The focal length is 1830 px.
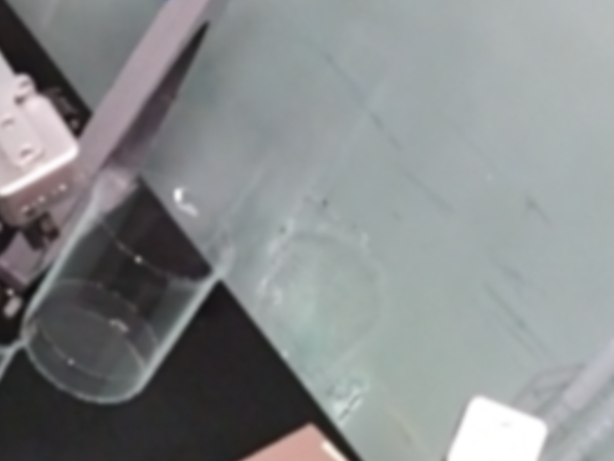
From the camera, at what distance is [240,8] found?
1250 mm

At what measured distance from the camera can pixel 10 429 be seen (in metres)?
1.065

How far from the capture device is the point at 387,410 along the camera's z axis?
1203 mm

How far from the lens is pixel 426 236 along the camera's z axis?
3.821ft

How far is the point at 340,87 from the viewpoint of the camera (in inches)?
47.17

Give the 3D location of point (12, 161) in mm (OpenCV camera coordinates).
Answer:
(-121, -29, 752)

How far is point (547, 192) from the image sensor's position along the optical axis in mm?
1100

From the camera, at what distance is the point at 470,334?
3.773ft

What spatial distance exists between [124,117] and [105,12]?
249mm

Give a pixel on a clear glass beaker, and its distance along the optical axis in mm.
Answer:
(119, 308), 1068 mm

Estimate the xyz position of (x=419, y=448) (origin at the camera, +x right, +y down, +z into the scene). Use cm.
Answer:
(7.3, 14.0, 118.8)

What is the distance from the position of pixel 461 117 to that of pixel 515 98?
41mm

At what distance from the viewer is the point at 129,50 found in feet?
4.358
